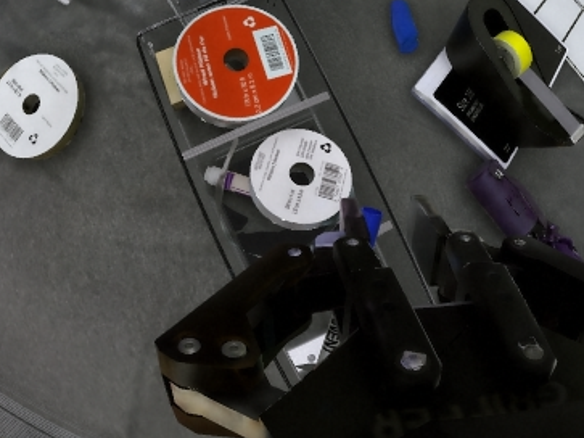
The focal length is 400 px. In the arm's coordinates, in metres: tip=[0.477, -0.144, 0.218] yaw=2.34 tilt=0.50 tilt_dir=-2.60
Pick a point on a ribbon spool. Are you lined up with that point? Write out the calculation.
Ribbon spool: pixel (314, 157)
Where the gripper would land: (318, 228)
Error right in the picture ~ -0.008 m
Error up in the picture ~ 0.056 m
Picture right, in the arm's axes = (cos(yaw), sin(yaw)) = (cos(2.34), sin(2.34)) = (-0.696, 0.718)
Picture up, in the arm's axes = (-sin(yaw), cos(yaw)) = (-0.718, -0.696)
Move = error right * picture right + error up * picture up = -0.008 * (-0.696, 0.718) + 0.056 * (-0.718, -0.696) = (-0.035, -0.045) m
Target = tip + move = (0.477, -0.144) + (-0.035, -0.045) = (0.442, -0.189) m
Distance to move = sqrt((-0.035)**2 + (-0.045)**2) = 0.057 m
Lined up (within 0.02 m)? 0.057 >= 0.02, so no
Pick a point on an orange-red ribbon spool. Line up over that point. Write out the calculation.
Orange-red ribbon spool: pixel (246, 90)
Where the gripper would land: (318, 228)
Error right in the picture ~ -0.064 m
Error up in the picture ~ 0.102 m
Picture right, in the arm's axes = (cos(yaw), sin(yaw)) = (cos(2.34), sin(2.34)) = (-0.696, 0.718)
Picture up, in the arm's axes = (-sin(yaw), cos(yaw)) = (-0.718, -0.696)
Move = error right * picture right + error up * picture up = -0.064 * (-0.696, 0.718) + 0.102 * (-0.718, -0.696) = (-0.029, -0.117) m
Target = tip + move = (0.477, -0.144) + (-0.029, -0.117) = (0.448, -0.261) m
Distance to move = sqrt((-0.029)**2 + (-0.117)**2) = 0.121 m
Lined up to begin with (within 0.02 m)? 0.121 >= 0.02, so no
